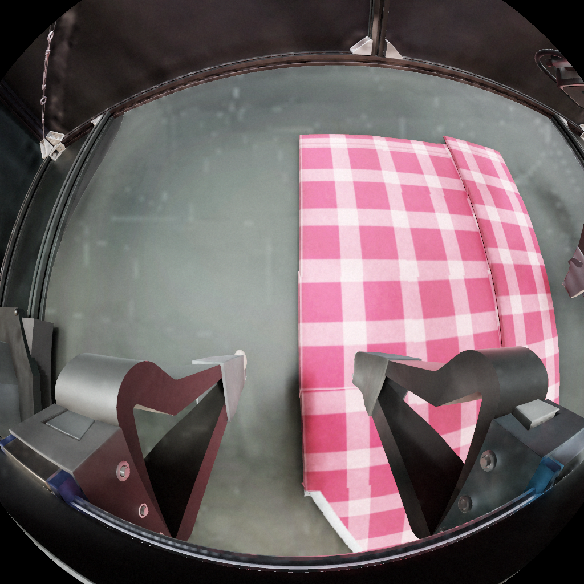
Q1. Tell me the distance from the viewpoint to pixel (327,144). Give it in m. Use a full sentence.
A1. The camera sees pixel (327,144) at a depth of 0.190 m.

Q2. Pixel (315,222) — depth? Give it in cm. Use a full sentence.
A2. Measured from the camera, pixel (315,222) is 17.0 cm away.

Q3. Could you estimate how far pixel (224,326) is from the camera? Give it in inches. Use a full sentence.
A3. From the viewpoint of this photo, pixel (224,326) is 6.4 in away.

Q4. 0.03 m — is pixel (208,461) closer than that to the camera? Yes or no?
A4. no

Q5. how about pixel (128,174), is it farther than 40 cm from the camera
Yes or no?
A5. no

